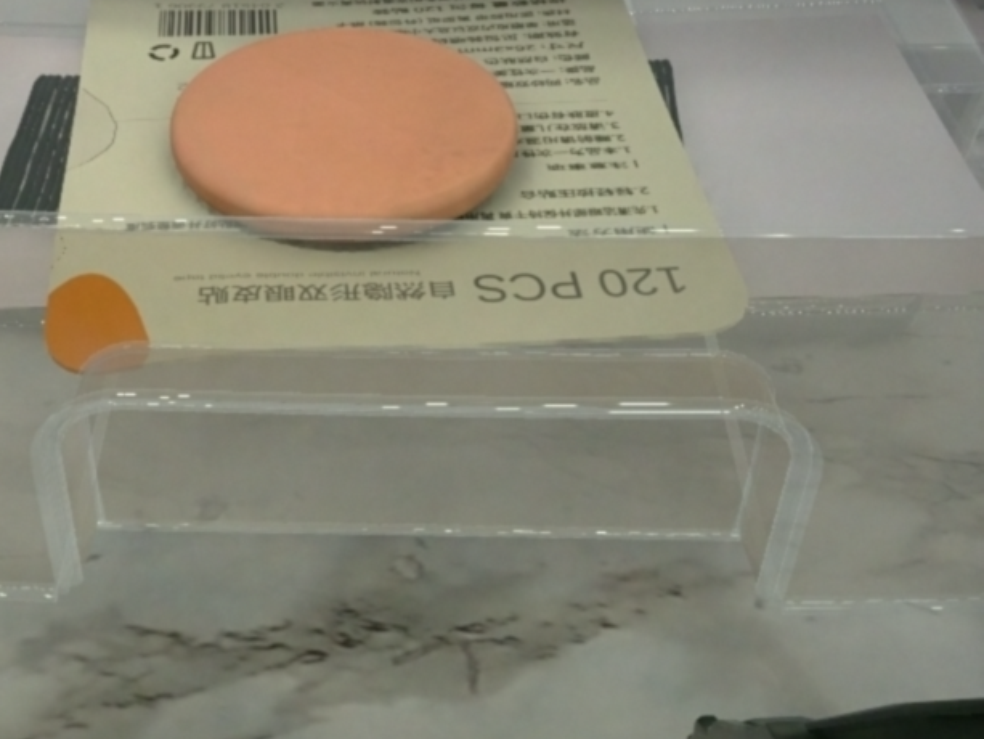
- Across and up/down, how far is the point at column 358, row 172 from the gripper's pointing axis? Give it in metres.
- Shift 0.003 m right and 0.011 m up.
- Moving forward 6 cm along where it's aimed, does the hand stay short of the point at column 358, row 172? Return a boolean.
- true
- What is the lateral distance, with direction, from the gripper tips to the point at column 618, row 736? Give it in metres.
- Approximately 0.047 m right.
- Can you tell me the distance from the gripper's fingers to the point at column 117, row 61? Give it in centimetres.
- About 16.1 cm.
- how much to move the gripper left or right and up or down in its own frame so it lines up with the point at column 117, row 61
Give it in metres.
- It's 0.039 m left and 0.019 m up.
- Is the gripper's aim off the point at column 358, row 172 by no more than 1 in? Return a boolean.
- true
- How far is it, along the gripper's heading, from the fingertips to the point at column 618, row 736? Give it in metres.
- The point at column 618, row 736 is 0.103 m ahead.
